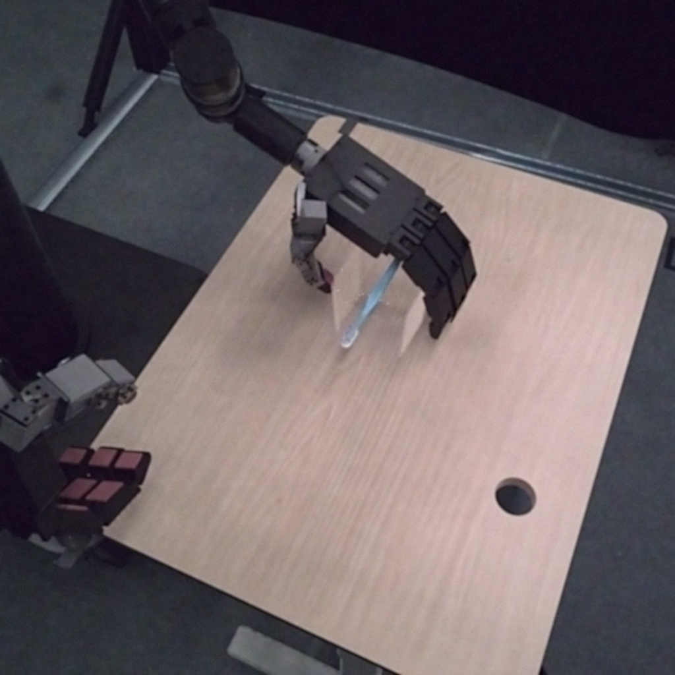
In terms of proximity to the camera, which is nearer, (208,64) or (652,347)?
(208,64)

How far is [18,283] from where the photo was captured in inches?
45.18

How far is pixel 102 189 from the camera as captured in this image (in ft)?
7.01

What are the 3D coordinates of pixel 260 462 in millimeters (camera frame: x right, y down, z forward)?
(-97, 158, 996)

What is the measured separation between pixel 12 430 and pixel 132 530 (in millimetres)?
402

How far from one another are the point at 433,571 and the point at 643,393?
3.413ft

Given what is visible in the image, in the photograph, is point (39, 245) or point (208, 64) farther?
point (39, 245)

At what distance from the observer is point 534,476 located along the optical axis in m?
0.98

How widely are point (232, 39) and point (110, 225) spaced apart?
83.4 centimetres

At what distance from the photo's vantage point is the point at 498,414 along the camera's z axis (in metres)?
1.03

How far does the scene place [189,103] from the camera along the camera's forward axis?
2336 mm

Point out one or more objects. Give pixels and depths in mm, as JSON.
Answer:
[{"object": "light blue toothbrush", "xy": [389, 271], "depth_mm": 1044}]

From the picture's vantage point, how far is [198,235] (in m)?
2.04

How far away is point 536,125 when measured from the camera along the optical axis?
227.7cm

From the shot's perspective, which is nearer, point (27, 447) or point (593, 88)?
point (27, 447)

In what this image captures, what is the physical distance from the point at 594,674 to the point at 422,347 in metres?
0.77

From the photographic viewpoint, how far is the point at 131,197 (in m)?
2.12

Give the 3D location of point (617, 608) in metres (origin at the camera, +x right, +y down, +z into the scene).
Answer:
(0.534, 0.515, 1.503)
